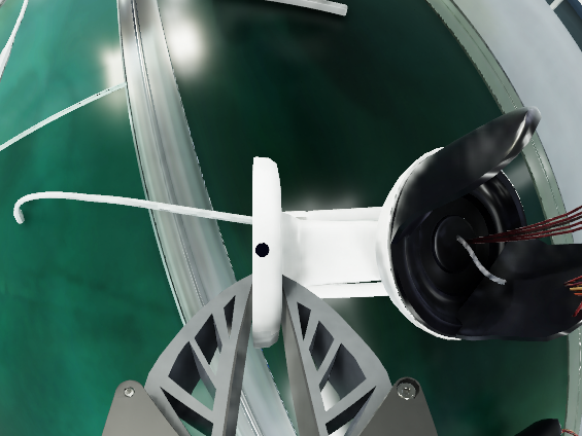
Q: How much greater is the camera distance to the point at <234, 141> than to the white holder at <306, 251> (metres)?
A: 0.088 meters.
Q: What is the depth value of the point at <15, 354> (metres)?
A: 0.173 meters.
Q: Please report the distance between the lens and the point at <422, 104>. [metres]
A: 0.248 meters.
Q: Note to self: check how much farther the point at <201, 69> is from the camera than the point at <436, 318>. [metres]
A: 0.125 meters.
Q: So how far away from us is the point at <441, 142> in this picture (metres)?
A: 0.244 meters.
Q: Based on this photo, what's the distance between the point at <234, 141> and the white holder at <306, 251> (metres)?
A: 0.128 meters.
